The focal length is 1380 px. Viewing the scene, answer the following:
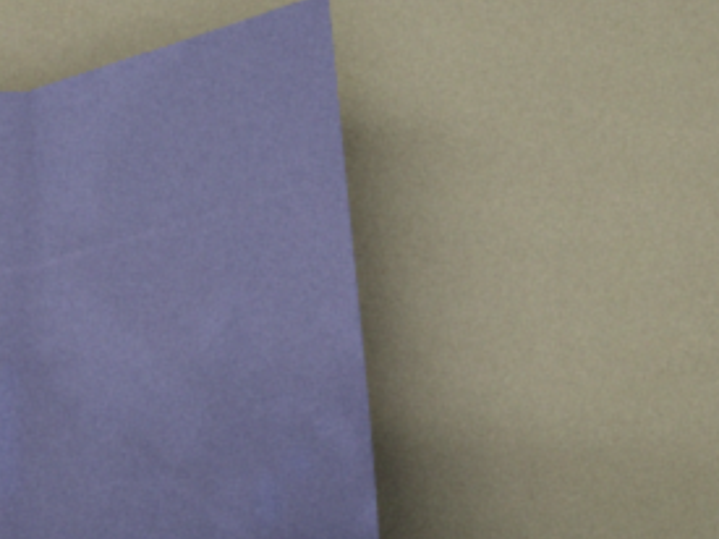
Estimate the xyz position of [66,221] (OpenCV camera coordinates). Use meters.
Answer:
(-0.031, -0.005, 0.145)

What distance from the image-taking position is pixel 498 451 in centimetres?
14.9

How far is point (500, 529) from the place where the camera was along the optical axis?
145 mm

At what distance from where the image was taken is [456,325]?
0.16 meters

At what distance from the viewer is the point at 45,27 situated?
0.560 ft

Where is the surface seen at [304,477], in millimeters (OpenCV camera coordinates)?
(-5, 18, 122)

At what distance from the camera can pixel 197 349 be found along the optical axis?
133mm

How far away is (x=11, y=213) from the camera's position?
0.484 ft

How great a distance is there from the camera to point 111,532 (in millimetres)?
125

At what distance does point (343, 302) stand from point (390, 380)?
0.081ft

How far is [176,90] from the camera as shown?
14.6 centimetres

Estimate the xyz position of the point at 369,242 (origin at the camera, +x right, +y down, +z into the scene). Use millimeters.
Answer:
(1, -3, 160)

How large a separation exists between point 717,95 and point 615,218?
0.90 inches

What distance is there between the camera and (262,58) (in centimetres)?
14.3
